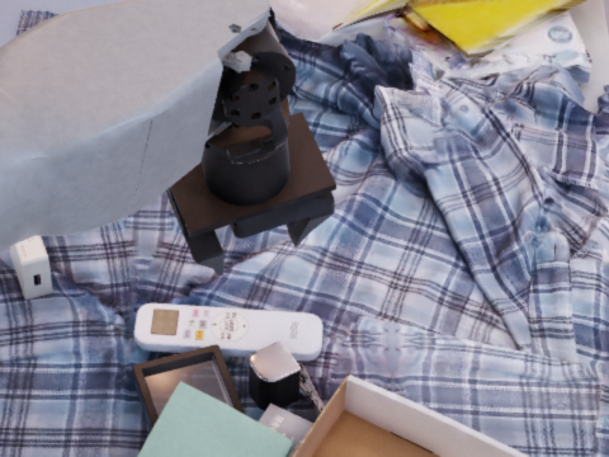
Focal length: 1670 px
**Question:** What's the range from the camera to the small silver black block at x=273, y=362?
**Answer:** Looks like 1.28 m.

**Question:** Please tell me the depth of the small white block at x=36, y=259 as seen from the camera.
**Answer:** Maybe 1.33 m.

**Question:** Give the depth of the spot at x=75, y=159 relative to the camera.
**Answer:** About 0.89 m.

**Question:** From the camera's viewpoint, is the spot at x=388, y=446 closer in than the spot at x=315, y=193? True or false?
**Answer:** False

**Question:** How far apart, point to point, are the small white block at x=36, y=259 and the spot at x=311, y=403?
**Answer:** Around 0.25 m, point to point.

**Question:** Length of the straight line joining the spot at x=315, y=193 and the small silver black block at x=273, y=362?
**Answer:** I get 0.22 m.

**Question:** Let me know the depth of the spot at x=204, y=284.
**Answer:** Depth: 1.37 m.

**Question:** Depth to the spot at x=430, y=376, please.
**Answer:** Around 1.33 m.

